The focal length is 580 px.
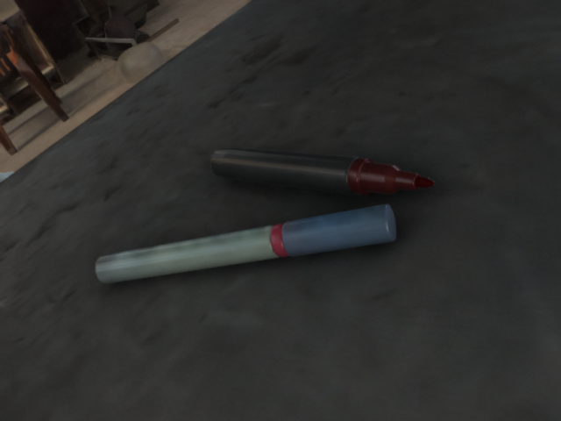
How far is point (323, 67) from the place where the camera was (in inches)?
14.26

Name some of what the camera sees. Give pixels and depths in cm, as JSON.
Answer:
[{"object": "dark grey marker", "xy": [363, 180], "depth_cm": 23.2}]

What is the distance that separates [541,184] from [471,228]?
3.1 centimetres

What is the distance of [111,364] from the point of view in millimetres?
223

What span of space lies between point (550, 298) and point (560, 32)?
169 mm

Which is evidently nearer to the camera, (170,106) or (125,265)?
(125,265)

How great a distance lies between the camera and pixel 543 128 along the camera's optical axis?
0.230 metres

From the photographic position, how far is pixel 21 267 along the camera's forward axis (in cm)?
31.3

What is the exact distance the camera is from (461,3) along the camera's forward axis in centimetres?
35.4

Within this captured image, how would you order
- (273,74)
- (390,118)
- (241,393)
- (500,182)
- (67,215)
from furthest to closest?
(273,74), (67,215), (390,118), (500,182), (241,393)

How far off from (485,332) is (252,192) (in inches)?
5.53

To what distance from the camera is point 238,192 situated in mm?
285

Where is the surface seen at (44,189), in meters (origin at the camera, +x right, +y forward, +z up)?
(-0.158, 0.386, 0.014)

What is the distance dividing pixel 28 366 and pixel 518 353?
192 millimetres

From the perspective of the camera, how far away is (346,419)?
164 millimetres

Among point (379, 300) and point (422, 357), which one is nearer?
point (422, 357)

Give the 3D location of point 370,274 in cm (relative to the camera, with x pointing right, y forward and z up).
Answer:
(3.2, 20.6, -2.3)

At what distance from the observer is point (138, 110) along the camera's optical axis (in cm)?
43.4
